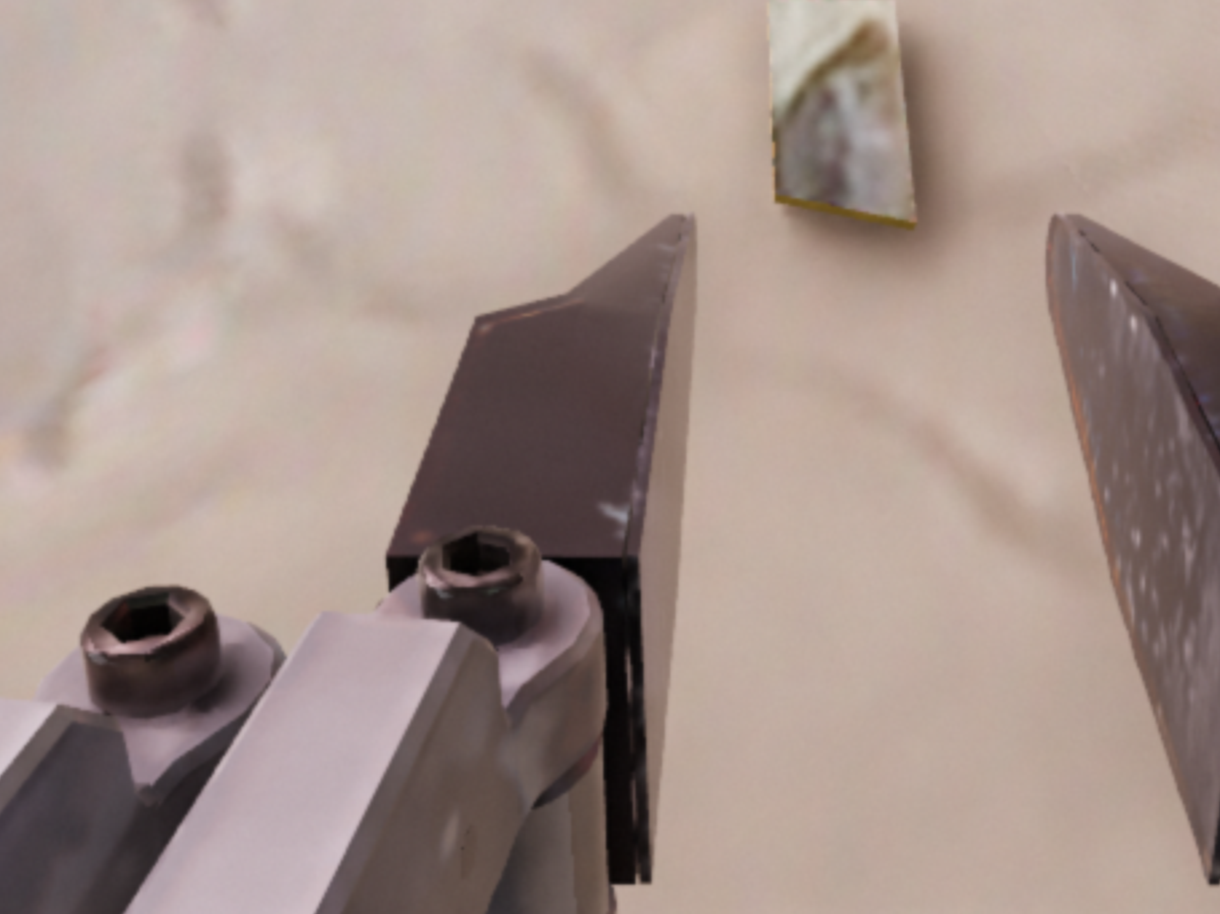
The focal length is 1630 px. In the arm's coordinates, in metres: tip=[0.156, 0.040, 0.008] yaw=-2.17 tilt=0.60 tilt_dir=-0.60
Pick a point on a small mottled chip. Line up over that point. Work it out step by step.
Small mottled chip: at (829, 111)
Spot straight below the gripper: (850, 307)
Error right in the picture ≈ -0.003 m
Error up in the picture ≈ 0.020 m
Picture right, in the arm's axes = (cos(yaw), sin(yaw)) = (cos(-2.17), sin(-2.17)) = (-0.564, -0.826)
Picture up, in the arm's axes = (-sin(yaw), cos(yaw)) = (0.826, -0.564)
Move = error right · picture right + error up · picture up = -0.003 · (-0.564, -0.826) + 0.020 · (0.826, -0.564) = (0.018, -0.009) m
Goal = tip + move = (0.156, 0.040) + (0.018, -0.009) = (0.174, 0.031) m
Distance to move = √(0.018² + (-0.009)²) = 0.02012 m
Lined up to begin with (within 0.02 m)? 0.02012 ≥ 0.02, so no
